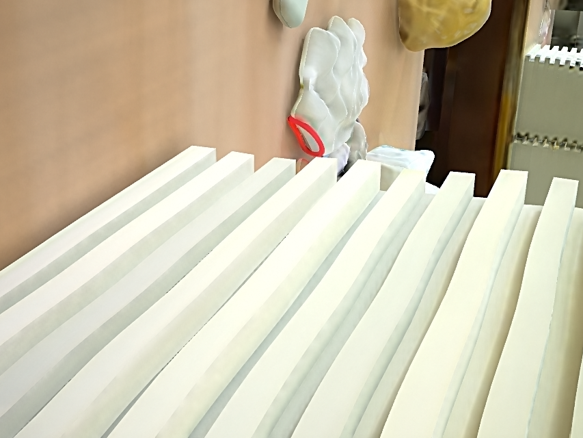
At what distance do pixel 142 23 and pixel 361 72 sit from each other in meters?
0.426

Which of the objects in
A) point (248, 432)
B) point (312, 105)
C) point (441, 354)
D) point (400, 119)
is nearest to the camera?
point (248, 432)

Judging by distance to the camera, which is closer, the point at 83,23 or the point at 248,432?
the point at 248,432

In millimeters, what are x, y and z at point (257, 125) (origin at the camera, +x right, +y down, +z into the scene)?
(-31, -85, 756)

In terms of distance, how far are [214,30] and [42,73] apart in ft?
0.702

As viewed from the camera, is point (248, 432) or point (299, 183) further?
point (299, 183)

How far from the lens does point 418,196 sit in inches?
21.32

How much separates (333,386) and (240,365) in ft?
0.198

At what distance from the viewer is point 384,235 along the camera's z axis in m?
0.471

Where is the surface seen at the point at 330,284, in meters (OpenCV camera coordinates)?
(0.020, 0.033, 0.415)

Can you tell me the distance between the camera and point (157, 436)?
0.308m

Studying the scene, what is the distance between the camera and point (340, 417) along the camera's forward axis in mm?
316

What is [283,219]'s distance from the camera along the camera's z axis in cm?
49.6

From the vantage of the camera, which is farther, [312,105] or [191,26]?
[312,105]

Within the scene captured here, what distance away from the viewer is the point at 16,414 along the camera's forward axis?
1.089 feet

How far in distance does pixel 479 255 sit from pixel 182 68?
285 millimetres

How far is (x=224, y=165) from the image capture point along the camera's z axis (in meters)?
0.579

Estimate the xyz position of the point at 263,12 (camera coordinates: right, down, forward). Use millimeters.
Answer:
(-25, -181, 729)

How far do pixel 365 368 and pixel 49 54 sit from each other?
25.4 centimetres

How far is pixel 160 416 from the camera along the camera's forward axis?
0.317 m

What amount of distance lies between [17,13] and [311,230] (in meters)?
0.193

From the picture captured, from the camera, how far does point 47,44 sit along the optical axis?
0.459 m

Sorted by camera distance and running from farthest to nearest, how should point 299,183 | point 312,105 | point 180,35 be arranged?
point 312,105, point 180,35, point 299,183
